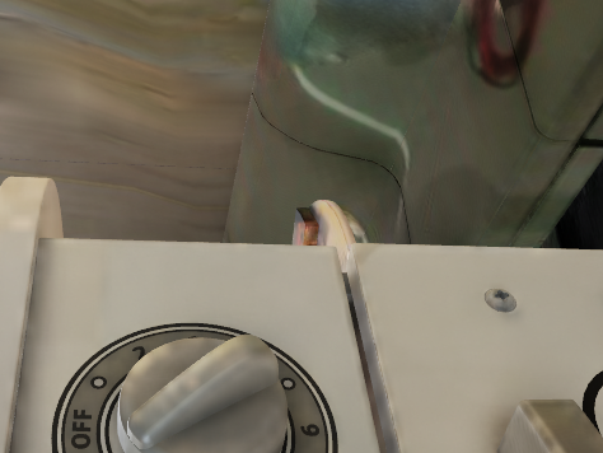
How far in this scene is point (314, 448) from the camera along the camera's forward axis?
0.669 ft

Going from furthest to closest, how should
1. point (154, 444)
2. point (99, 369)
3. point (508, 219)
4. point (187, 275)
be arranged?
point (508, 219) → point (187, 275) → point (99, 369) → point (154, 444)

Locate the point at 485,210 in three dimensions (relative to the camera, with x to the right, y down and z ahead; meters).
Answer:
(0.381, -0.034, 2.026)

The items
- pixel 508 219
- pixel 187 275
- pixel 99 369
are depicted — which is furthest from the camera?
pixel 508 219

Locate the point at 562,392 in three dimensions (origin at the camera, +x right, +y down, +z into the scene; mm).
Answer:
(59, 37, 224)

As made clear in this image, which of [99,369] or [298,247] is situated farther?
[298,247]

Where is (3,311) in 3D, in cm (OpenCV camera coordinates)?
(-6.6, 1.9, 21.2)

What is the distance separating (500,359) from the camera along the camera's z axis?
0.751 feet

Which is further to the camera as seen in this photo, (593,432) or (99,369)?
(99,369)

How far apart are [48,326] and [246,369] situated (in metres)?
0.052

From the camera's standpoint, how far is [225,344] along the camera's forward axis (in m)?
0.197

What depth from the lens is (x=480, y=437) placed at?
0.211 meters

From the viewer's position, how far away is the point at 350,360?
223 millimetres

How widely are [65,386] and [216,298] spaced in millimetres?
43

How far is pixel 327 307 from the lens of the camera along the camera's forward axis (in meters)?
0.235

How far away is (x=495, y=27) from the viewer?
198.1cm

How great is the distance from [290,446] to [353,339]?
0.035 metres

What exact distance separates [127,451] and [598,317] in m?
0.122

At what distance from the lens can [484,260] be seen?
254mm

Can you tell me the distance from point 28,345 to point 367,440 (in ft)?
0.252

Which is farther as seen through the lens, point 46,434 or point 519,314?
point 519,314

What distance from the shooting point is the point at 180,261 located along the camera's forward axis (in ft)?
0.784
